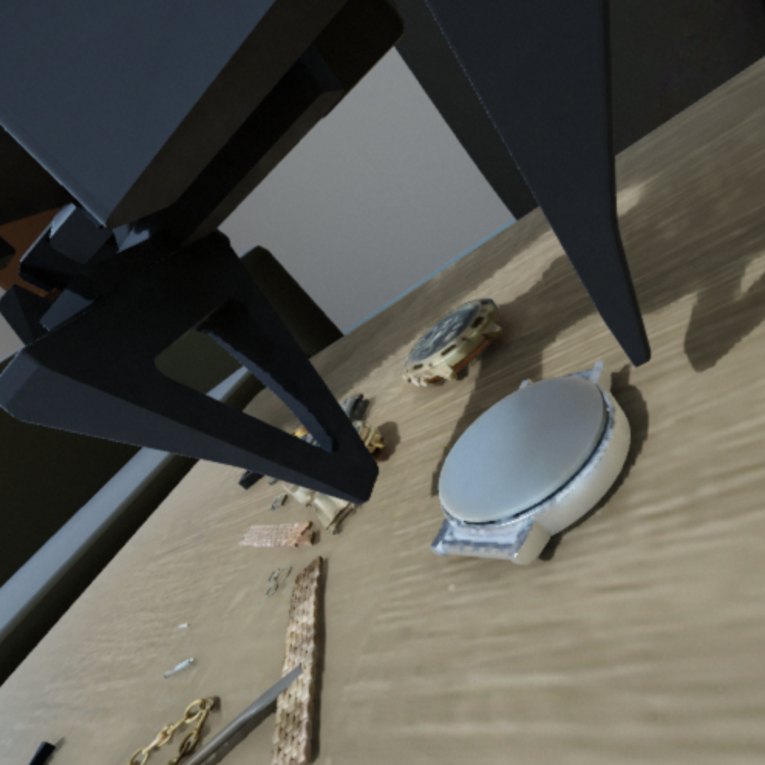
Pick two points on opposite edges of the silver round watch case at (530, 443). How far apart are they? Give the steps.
Actual size ≈ 4.3 cm
Endpoints: (445, 507), (601, 390)
Size in pixels = √((601 - 445)² + (507 - 390)²) = 195 px
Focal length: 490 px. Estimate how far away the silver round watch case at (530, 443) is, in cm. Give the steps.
Distance = focal length × actual size / size in pixels = 490 × 4.3 / 195 = 10.8 cm
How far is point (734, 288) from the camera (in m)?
0.123
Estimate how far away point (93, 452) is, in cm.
142.0
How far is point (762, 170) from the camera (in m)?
0.159
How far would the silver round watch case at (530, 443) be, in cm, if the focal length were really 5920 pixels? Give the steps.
Distance = focal length × actual size / size in pixels = 5920 × 4.3 / 195 = 130.5 cm
